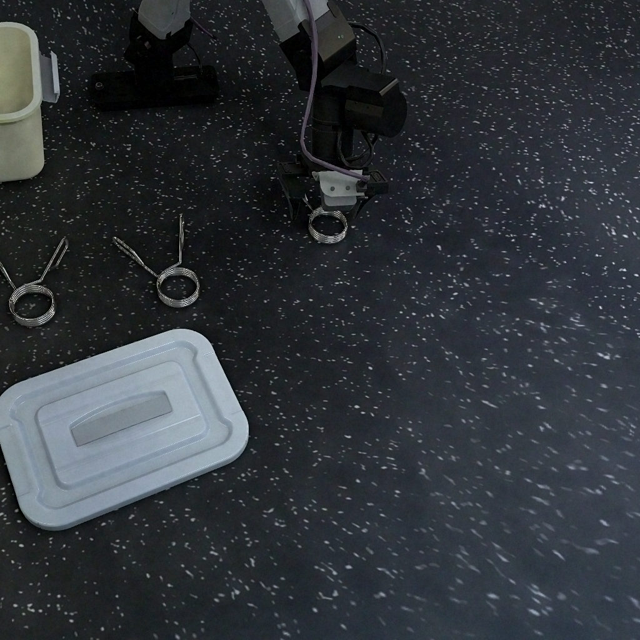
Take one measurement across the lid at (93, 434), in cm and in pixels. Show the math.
True size: about 28.2 cm
Edges: (8, 469), (228, 381)
Size in the image = sqrt((228 - 8)^2 + (469 - 381)^2) = 237 px
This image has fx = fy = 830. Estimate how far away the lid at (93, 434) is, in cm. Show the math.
Distance from the camera = focal length * true size / size in the image = 830 * 28.2 / 237 = 98.8 cm
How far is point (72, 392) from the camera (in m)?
1.04
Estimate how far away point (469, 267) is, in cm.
121.8
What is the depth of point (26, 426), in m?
1.01
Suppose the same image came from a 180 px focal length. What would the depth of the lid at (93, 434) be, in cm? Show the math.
Distance from the camera = focal length * true size / size in the image = 180 * 28.2 / 237 = 21.4 cm
